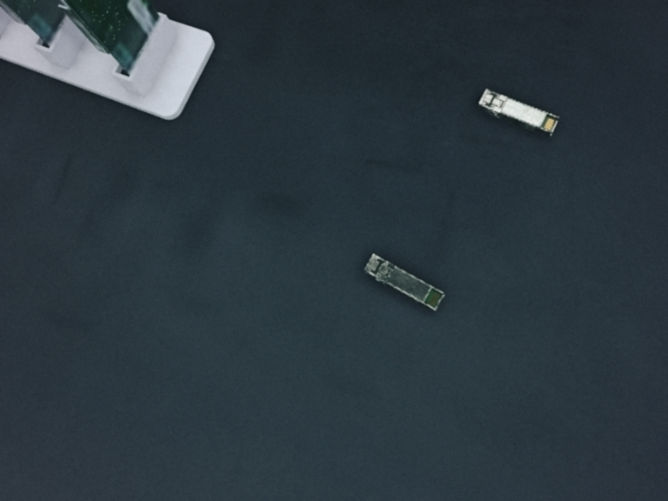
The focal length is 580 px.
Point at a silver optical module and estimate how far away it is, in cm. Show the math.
Pixel: (509, 111)
Edge pixels: (481, 98), (554, 127)
Size in the image = √((554 − 481)² + (127 − 98)²) = 79 px
Actual size ≈ 5.7 cm
Distance = focal length × actual size ÷ size in the image = 580 × 5.7 ÷ 79 = 41.8 cm
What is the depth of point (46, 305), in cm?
43.6
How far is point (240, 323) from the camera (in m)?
0.415
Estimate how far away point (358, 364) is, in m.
0.398
